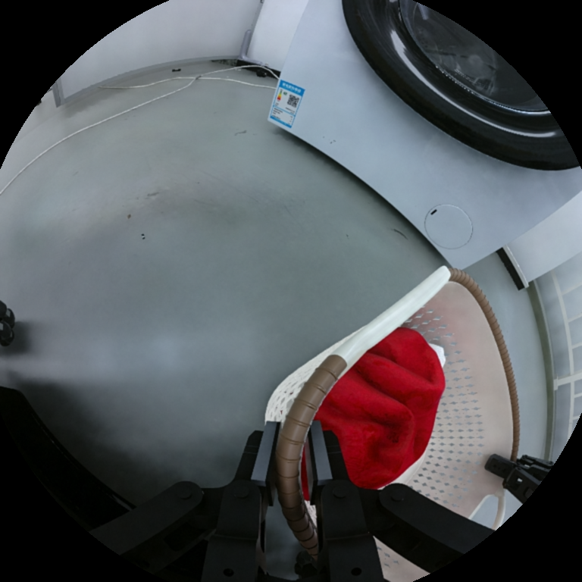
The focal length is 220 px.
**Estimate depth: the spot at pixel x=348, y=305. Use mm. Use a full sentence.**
The estimated depth of the spot at pixel x=348, y=305 from the camera is 314 millimeters.

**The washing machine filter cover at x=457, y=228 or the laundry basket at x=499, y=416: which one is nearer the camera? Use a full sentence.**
Checking the washing machine filter cover at x=457, y=228 against the laundry basket at x=499, y=416, the one with less depth is the laundry basket.

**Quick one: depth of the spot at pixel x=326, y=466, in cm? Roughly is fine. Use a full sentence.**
The spot at pixel x=326, y=466 lies at roughly 6 centimeters from the camera.

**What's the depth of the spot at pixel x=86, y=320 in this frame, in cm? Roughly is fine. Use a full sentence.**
In camera coordinates, the spot at pixel x=86, y=320 has a depth of 19 centimeters.

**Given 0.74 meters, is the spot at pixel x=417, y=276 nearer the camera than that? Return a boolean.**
true

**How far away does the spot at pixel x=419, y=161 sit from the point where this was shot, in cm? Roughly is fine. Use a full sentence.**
The z-distance from the camera to the spot at pixel x=419, y=161 is 31 centimeters.

